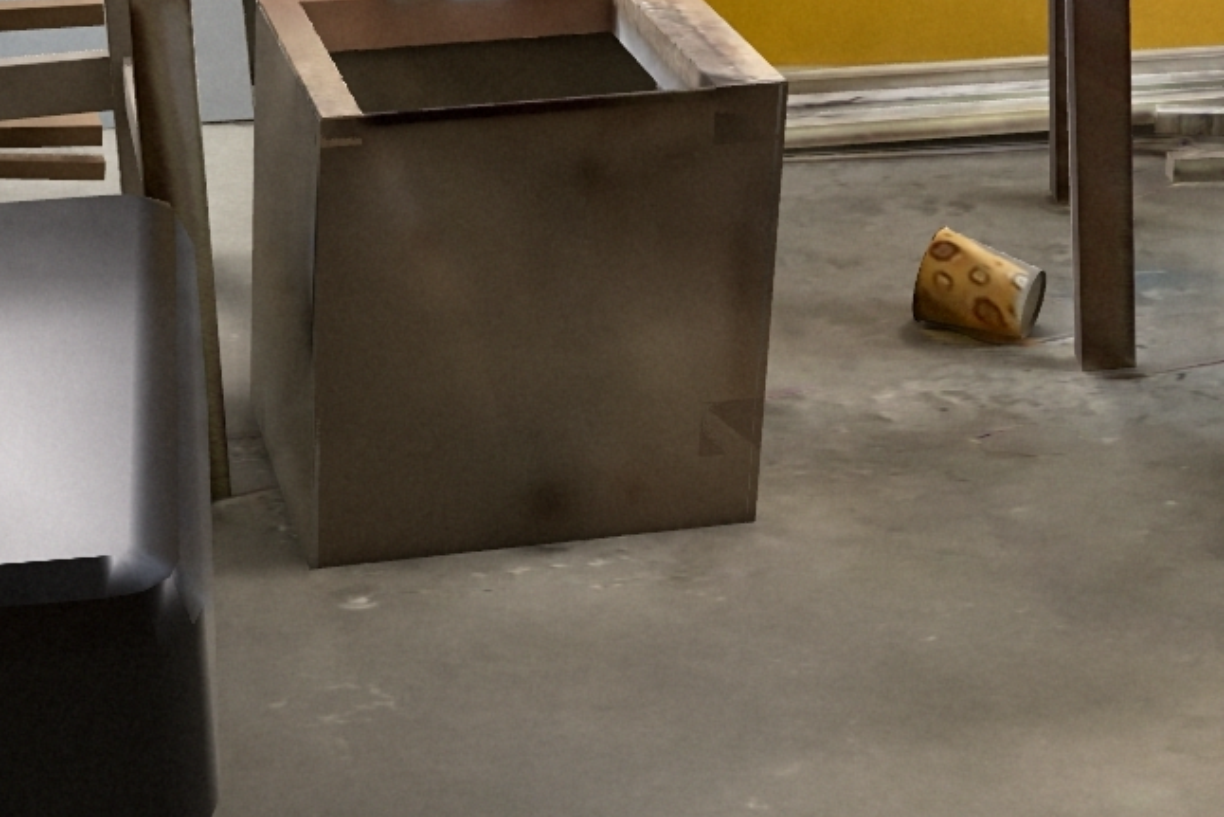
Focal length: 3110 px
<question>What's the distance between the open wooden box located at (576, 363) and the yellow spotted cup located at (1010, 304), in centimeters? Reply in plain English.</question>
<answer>My estimate is 51 cm.</answer>
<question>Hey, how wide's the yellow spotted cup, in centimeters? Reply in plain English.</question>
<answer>Somewhere near 7 cm.</answer>
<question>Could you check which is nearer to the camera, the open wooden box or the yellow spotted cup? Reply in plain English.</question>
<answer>Looks like the open wooden box.</answer>
